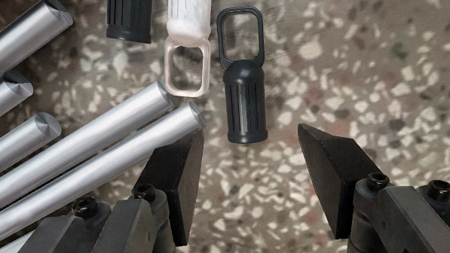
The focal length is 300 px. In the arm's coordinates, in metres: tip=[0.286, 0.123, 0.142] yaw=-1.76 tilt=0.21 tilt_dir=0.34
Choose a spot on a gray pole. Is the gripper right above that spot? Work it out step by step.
Gray pole: pixel (14, 43)
Spot straight below the gripper: (255, 113)
Gap right in the picture ≈ -0.155 m
Gap up in the picture ≈ 0.051 m
Picture right, in the arm's axes = (cos(yaw), sin(yaw)) = (cos(-1.76), sin(-1.76)) = (-0.188, -0.982)
Picture up, in the arm's axes = (-sin(yaw), cos(yaw)) = (0.982, -0.188)
Move = gap right * picture right + gap up * picture up = -0.155 * (-0.188, -0.982) + 0.051 * (0.982, -0.188) = (0.079, 0.143) m
New position = tip + move = (0.286, 0.123) + (0.079, 0.143) = (0.365, 0.266) m
Length of the move = sqrt(0.079^2 + 0.143^2) = 0.163 m
Lined up (within 0.02 m)? 0.163 >= 0.02, so no
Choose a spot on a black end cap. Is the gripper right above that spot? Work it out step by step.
Black end cap: pixel (250, 86)
Spot straight below the gripper: (255, 113)
Gap right in the picture ≈ -0.002 m
Gap up in the picture ≈ 0.018 m
Picture right, in the arm's axes = (cos(yaw), sin(yaw)) = (cos(-1.76), sin(-1.76)) = (-0.188, -0.982)
Picture up, in the arm's axes = (-sin(yaw), cos(yaw)) = (0.982, -0.188)
Move = gap right * picture right + gap up * picture up = -0.002 * (-0.188, -0.982) + 0.018 * (0.982, -0.188) = (0.018, -0.001) m
New position = tip + move = (0.286, 0.123) + (0.018, -0.001) = (0.304, 0.122) m
Length of the move = sqrt(0.018^2 + (-0.001)^2) = 0.018 m
Lined up (within 0.02 m)? 0.018 < 0.02, so yes
